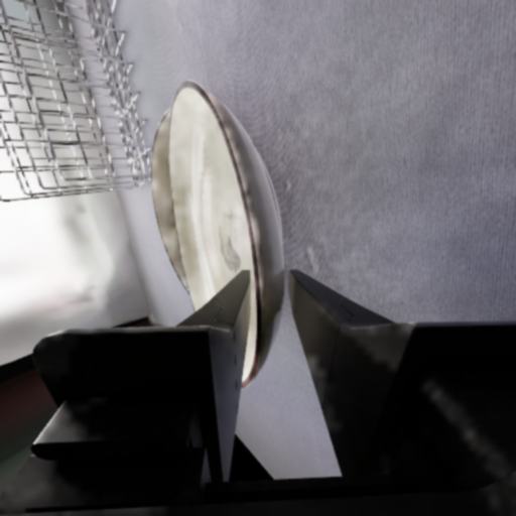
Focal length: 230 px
**Should the jaws be shifted right to match up with the wire dish rack at [47, 42]?
1: No
2: Yes**
1

**left/right + up/down from the gripper's centerline to pixel [195, 154]
1: left by 50mm; down by 56mm
2: right by 50mm; down by 56mm
3: right by 50mm; up by 56mm
4: left by 50mm; up by 56mm**
4

**Does the end effector need a leftward or rightward shift to align with pixel [225, 151]?
1: right
2: left**
2

